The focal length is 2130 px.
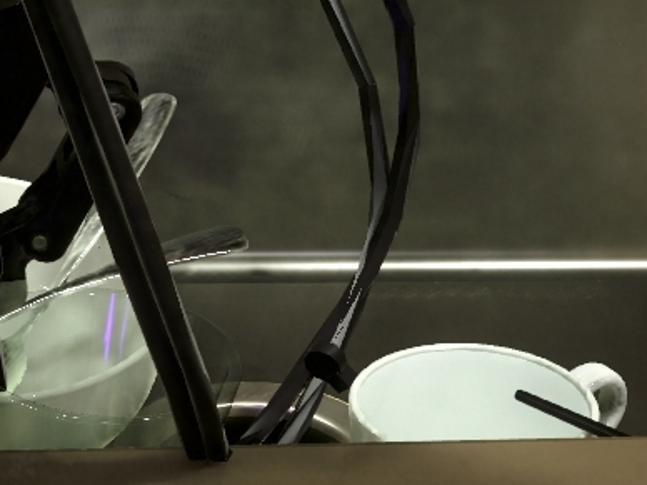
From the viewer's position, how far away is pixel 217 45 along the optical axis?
0.90 m

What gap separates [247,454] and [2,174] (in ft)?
1.41

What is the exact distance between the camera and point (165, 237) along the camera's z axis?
0.93 m

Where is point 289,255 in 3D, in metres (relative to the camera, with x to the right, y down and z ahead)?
(-0.015, 0.006, 0.943)

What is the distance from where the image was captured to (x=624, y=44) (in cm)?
92.7

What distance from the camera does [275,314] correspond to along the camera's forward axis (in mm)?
923

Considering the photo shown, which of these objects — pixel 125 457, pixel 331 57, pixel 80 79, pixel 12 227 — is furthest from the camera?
pixel 331 57

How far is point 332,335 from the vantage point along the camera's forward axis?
0.56 meters

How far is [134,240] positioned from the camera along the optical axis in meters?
0.45

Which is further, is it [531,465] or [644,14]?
[644,14]

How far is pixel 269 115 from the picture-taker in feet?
3.00

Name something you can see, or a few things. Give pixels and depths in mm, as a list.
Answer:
- spoon (229, 234): 831 mm
- utensil (599, 429): 733 mm

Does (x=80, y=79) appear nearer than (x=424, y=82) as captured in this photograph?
Yes

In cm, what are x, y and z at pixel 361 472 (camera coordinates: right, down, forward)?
(0.9, 5.4, 49.6)

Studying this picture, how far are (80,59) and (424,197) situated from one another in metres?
0.51

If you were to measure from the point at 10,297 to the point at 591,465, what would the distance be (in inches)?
8.44

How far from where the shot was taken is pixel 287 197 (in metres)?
0.93

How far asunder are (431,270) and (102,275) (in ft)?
0.61
